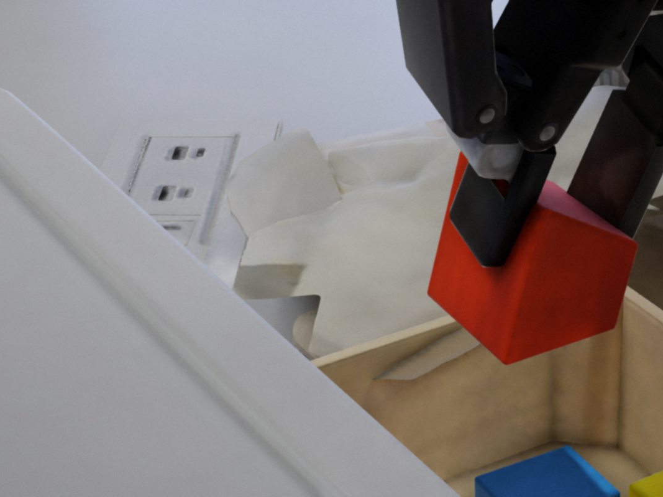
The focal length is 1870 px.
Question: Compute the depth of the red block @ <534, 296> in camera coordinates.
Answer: 44.3 cm.

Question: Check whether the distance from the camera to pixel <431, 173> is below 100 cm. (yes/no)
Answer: Yes.

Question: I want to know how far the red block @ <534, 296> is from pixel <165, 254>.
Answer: 11.0 cm.

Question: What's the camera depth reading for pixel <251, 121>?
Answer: 85.0 cm.

